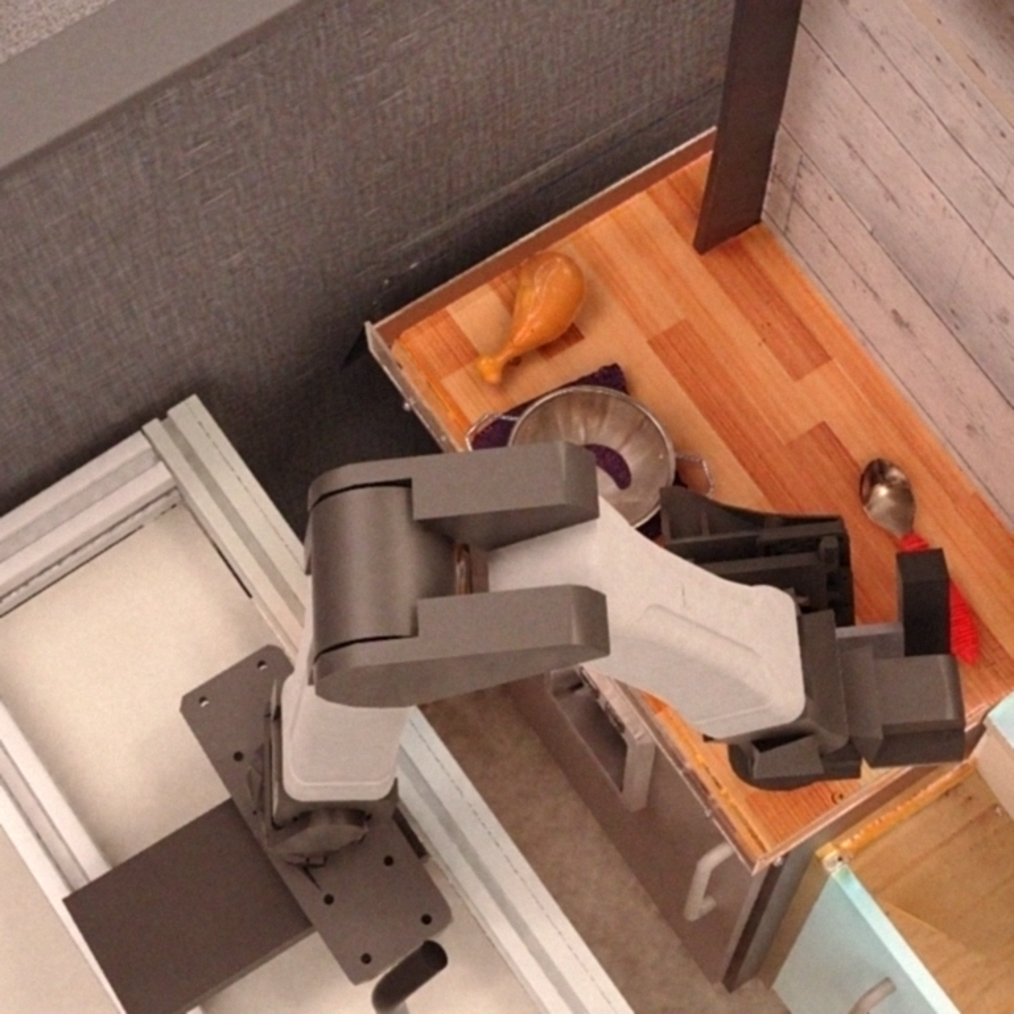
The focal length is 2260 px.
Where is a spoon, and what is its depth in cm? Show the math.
Location: (895, 498)
Opposite edges: (866, 515), (914, 500)
Size in pixels = sqrt((914 - 866)**2 + (515 - 500)**2) = 50 px
Physical size ~ 3.2 cm
Depth = focal length * physical size / size in pixels = 2260 * 3.2 / 50 = 144.6 cm
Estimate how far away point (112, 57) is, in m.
1.171
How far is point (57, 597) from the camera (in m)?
1.422
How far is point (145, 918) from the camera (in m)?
1.284
